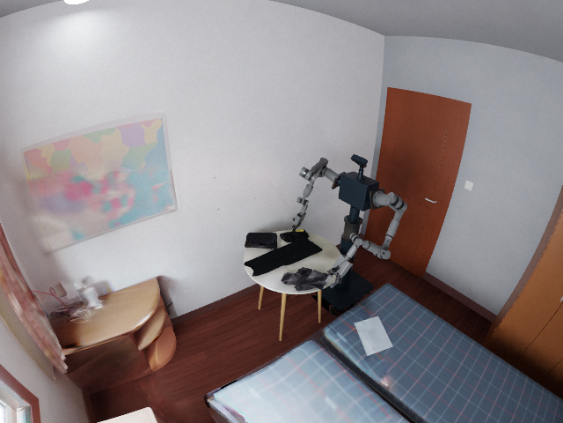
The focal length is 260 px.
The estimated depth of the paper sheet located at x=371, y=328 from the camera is 1.67 metres.
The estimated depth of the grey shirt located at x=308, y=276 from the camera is 1.83 metres.
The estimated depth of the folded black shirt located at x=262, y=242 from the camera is 2.16 metres.
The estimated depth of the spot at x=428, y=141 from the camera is 2.40 metres.
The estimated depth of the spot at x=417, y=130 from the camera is 2.48 metres.
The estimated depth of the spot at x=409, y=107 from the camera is 2.48 metres.
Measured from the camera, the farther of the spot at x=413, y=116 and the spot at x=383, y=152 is the spot at x=383, y=152.
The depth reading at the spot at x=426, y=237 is 2.73 metres.
